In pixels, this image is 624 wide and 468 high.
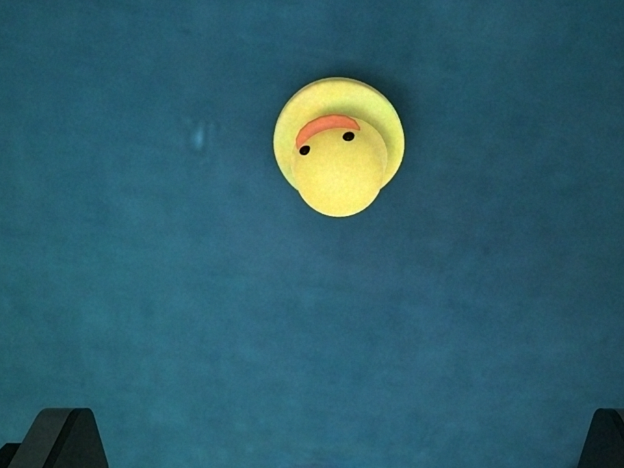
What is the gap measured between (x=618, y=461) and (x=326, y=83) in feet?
0.505

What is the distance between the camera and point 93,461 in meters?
0.103

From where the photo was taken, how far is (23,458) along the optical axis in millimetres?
89

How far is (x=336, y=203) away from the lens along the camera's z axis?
0.193 m

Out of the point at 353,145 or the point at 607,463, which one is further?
the point at 353,145

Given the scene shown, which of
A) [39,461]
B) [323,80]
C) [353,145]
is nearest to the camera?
[39,461]

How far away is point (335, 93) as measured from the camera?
0.690 ft

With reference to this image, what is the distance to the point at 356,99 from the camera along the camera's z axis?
21.1cm

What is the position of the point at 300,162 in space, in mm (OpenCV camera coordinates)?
(-4, -24, 196)

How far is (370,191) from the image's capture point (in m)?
0.194

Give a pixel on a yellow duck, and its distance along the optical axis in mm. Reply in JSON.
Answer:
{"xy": [323, 147], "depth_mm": 191}

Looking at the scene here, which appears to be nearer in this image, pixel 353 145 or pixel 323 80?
pixel 353 145

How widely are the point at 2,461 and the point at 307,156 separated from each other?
12.5 centimetres

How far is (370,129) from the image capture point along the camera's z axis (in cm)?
20.4

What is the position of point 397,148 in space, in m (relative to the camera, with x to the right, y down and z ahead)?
(0.032, -0.032, 0.220)

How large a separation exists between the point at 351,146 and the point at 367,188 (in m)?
0.014

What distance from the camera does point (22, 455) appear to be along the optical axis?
90 mm

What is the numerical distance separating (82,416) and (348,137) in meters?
0.121
